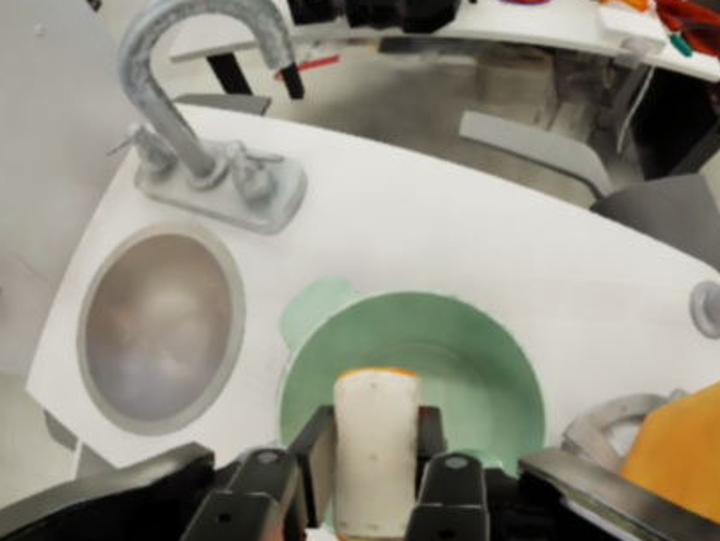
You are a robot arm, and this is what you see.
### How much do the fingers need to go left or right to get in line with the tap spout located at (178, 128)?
left: 138 millimetres

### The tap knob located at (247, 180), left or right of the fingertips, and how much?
left: 96 millimetres

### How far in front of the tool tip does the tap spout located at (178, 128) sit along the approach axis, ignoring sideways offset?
106 millimetres

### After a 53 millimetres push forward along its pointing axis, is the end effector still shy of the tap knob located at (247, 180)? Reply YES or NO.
YES

